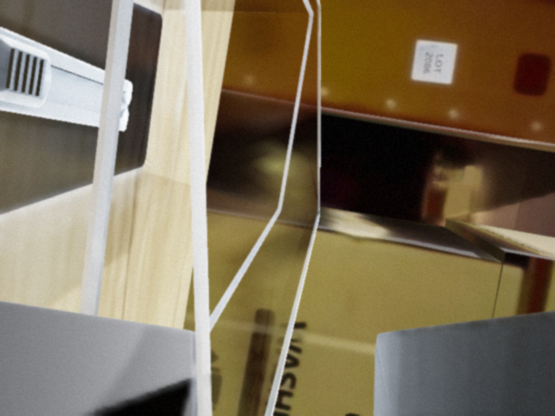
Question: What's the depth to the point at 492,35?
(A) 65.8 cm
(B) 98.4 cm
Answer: B

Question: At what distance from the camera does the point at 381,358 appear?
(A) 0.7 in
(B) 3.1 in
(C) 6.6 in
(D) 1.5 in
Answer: B

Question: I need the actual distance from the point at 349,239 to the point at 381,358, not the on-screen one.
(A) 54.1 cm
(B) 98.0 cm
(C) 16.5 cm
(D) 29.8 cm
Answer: B

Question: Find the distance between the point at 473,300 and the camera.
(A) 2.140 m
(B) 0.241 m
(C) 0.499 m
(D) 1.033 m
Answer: D

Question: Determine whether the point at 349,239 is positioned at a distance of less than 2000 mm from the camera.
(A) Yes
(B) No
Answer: A

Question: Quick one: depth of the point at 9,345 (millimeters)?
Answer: 27 mm

